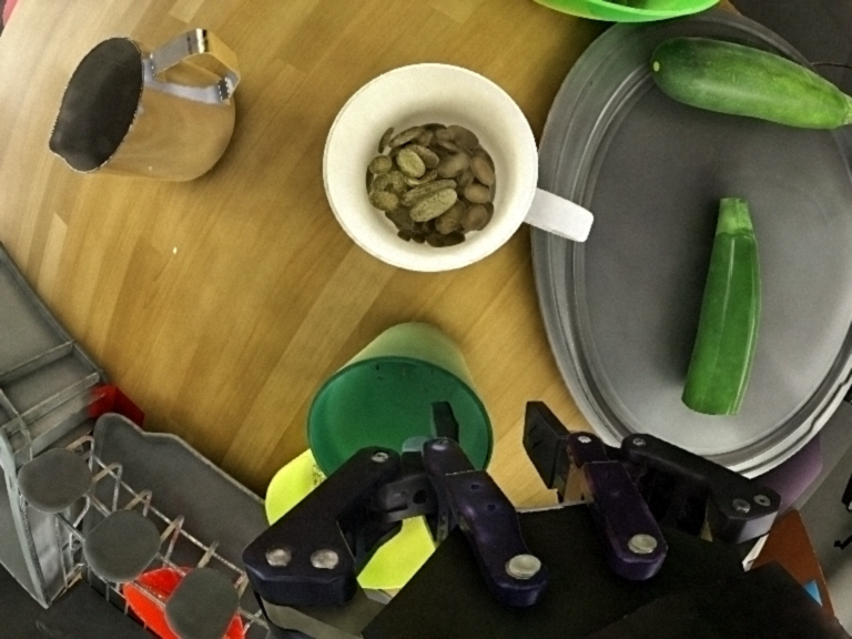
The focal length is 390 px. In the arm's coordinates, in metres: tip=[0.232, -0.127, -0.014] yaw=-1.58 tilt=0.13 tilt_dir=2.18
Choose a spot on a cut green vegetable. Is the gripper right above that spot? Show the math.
Cut green vegetable: pixel (733, 271)
Where the gripper would land: (477, 363)
Offset right in the image ≈ 0.142 m
Offset up in the image ≈ 0.068 m
Image right, in the arm's axes = (cos(yaw), sin(yaw)) = (cos(-1.58), sin(-1.58)) = (-0.009, -1.000)
Image up, in the arm's axes = (-sin(yaw), cos(yaw)) = (1.000, -0.009)
Move = offset right × image right + offset up × image up = 0.142 × (-0.009, -1.000) + 0.068 × (1.000, -0.009) = (0.067, -0.143) m
New position = tip + move = (0.232, -0.127) + (0.067, -0.143) = (0.299, -0.270) m
Length of the move = √(0.067² + (-0.143)²) = 0.158 m
Lined up (within 0.02 m)? 0.158 ≥ 0.02, so no
